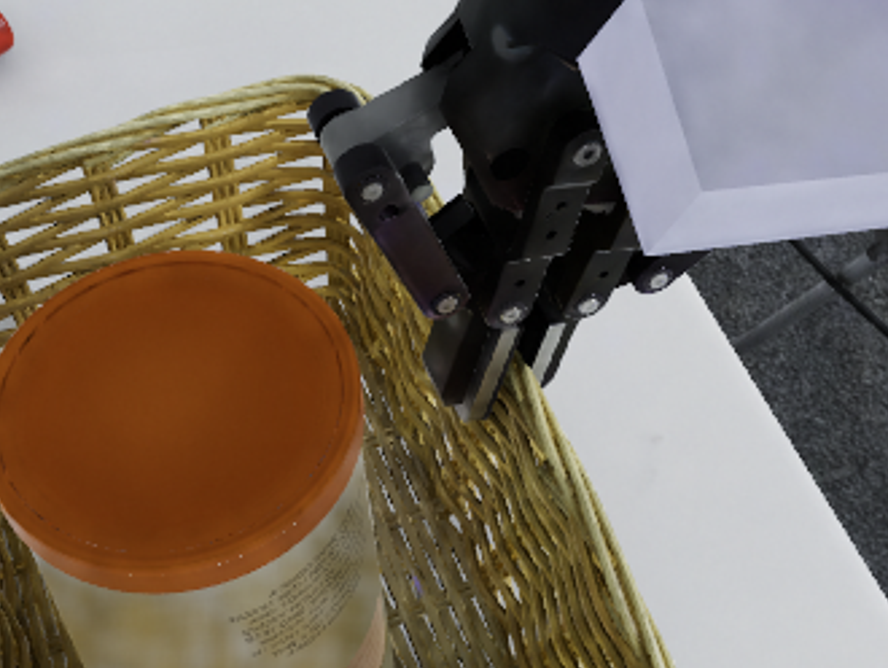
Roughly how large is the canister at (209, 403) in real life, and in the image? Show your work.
Physical size ~ 7.6 cm
Edge pixels: (0, 508), (349, 334)
Apparent size = sqrt((349 - 0)**2 + (508 - 334)**2) = 390 px
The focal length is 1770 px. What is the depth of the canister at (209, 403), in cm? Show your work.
Distance = focal length * physical size / apparent size = 1770 * 7.6 / 390 = 34.5 cm
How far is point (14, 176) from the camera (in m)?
0.495
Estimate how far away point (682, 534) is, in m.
0.508
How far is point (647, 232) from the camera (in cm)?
27.2
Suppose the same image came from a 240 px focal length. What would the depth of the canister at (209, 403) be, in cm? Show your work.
Distance = focal length * physical size / apparent size = 240 * 7.6 / 390 = 4.7 cm
